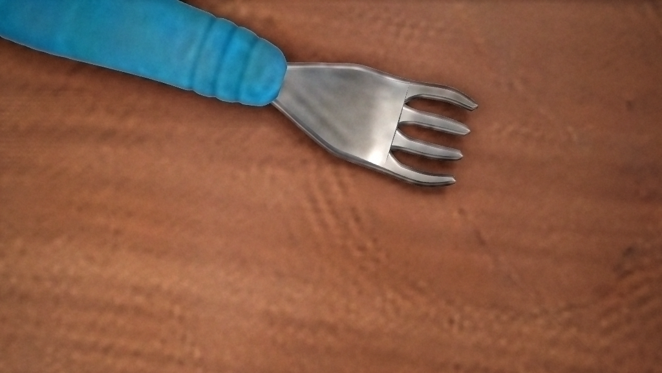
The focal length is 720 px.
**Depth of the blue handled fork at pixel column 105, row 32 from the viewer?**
6.7 inches

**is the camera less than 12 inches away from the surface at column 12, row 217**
yes

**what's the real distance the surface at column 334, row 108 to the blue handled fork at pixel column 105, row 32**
2.3 inches

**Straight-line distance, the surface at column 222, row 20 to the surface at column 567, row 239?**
4.1 inches

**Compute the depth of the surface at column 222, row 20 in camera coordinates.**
6.9 inches

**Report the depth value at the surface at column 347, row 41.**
7.5 inches

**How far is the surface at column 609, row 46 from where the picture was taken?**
7.5 inches

